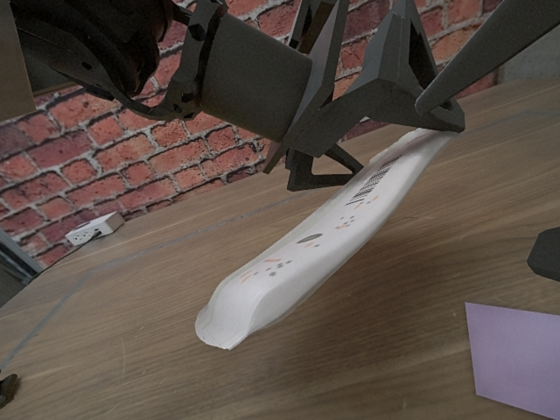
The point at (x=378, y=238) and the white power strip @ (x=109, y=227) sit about 773 mm from each other.
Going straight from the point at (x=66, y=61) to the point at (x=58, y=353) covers 417 mm.
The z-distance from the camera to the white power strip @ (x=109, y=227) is 702 mm.
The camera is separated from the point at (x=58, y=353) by 331 mm.
